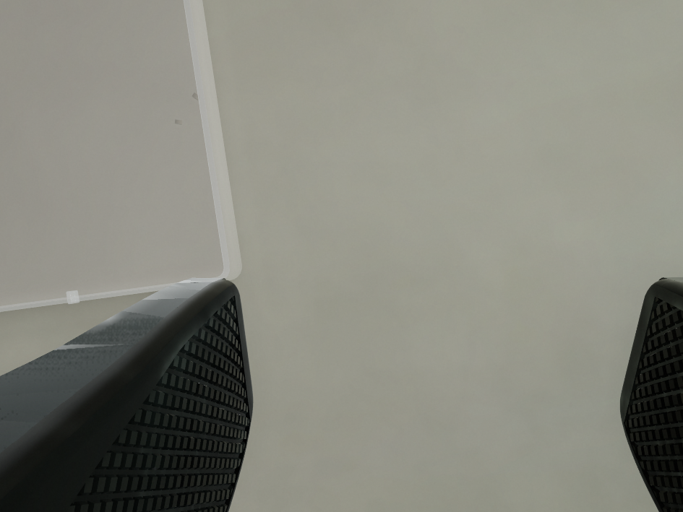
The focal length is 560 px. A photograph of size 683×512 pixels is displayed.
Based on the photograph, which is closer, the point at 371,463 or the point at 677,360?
the point at 677,360

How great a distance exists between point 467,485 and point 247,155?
0.385 feet

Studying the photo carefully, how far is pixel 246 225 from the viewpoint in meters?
0.165

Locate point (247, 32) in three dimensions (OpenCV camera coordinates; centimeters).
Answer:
(-2.6, -6.3, 16.5)

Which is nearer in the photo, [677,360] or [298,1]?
[677,360]

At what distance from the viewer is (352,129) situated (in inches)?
6.43

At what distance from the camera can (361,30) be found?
0.163 meters

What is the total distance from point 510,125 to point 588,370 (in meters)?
0.076

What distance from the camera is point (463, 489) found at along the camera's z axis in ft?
0.530

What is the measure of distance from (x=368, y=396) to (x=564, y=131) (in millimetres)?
97

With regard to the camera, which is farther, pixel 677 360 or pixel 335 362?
pixel 335 362

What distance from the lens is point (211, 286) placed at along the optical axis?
62 mm

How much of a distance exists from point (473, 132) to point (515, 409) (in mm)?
83

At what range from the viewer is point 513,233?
160mm

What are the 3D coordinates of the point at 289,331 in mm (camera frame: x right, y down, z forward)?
(-15, 22, 165)

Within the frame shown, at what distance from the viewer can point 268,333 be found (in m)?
0.165

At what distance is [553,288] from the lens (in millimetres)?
160

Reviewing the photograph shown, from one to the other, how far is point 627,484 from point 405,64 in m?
0.141

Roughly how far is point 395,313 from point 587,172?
0.228ft

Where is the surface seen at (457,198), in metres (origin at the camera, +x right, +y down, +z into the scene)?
(0.034, -0.017, 0.161)

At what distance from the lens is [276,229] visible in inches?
6.49
